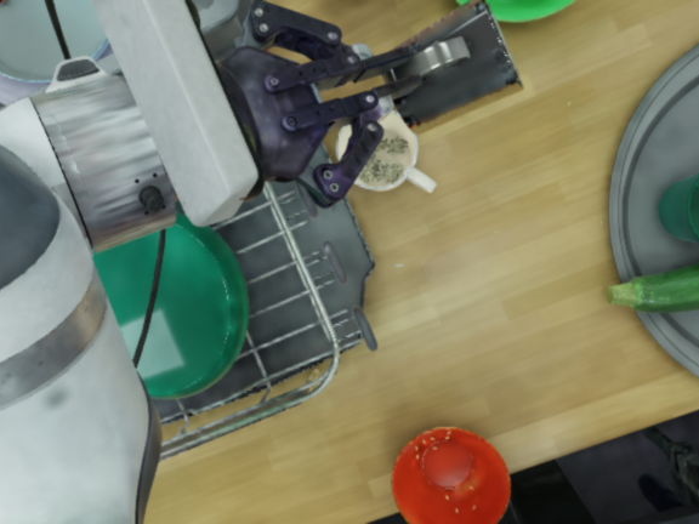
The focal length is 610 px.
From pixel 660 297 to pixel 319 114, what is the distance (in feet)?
1.215

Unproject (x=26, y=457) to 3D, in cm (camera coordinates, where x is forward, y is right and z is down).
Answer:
(23.3, -12.6, 7.6)

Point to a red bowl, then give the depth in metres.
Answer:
[444,457], 0.622 metres

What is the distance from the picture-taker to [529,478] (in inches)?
36.59

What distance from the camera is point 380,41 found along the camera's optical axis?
0.606m

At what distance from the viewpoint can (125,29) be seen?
0.264 m

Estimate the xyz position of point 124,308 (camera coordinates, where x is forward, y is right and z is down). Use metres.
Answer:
(0.560, -0.209, 0.043)

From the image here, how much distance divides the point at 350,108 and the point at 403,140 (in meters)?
0.224

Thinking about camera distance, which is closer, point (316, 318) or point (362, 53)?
point (362, 53)

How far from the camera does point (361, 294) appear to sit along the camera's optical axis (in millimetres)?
602

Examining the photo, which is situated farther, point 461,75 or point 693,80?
point 693,80

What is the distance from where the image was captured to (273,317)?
0.609 meters

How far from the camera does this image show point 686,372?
0.597 metres

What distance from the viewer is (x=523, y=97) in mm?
596

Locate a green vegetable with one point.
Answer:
(644, 295)

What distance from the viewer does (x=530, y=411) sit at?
2.011ft

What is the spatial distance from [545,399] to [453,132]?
0.279m

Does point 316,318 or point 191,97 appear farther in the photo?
point 316,318

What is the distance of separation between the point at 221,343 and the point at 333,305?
0.122 metres
